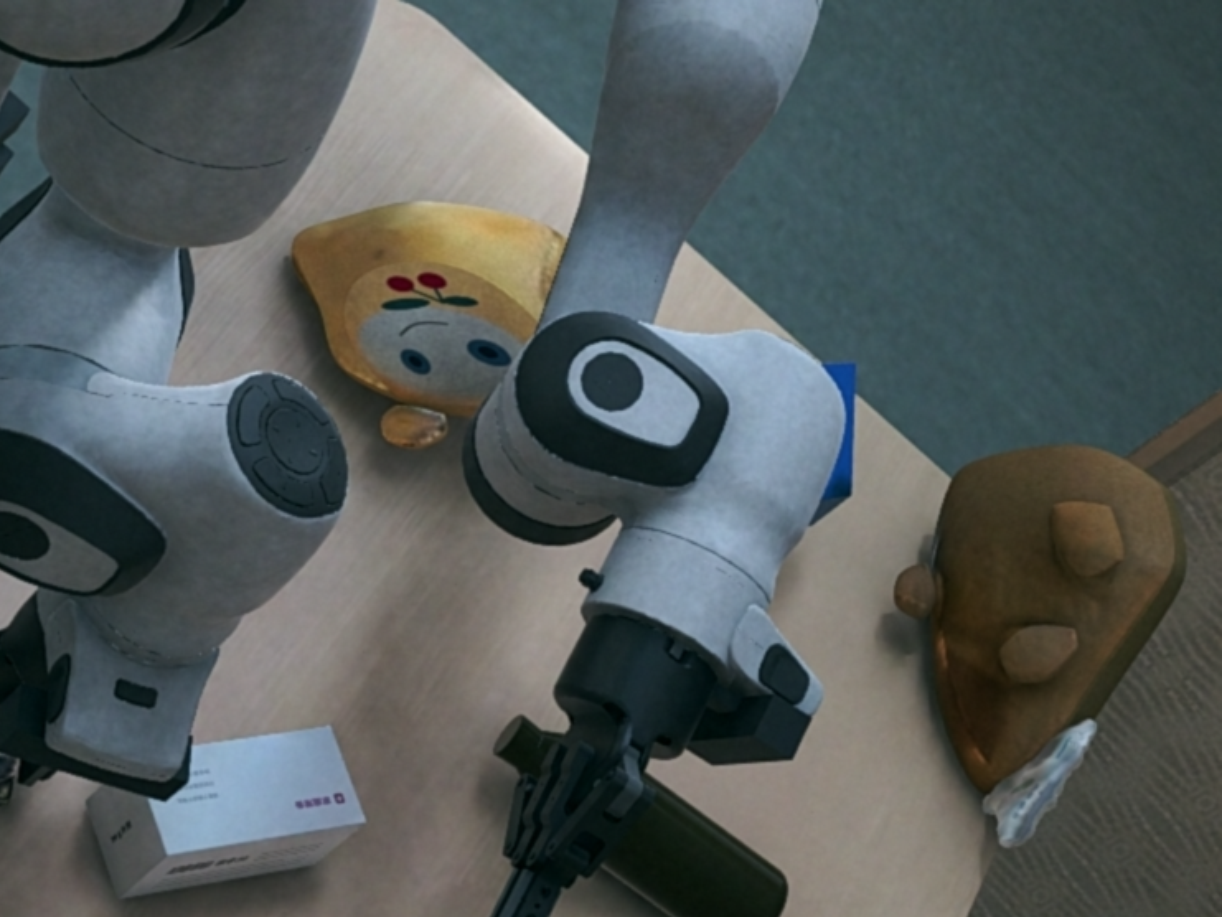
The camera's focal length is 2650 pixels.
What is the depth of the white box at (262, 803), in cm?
146.2
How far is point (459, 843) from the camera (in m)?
1.570
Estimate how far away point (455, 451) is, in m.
1.727
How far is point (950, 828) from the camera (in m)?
1.792
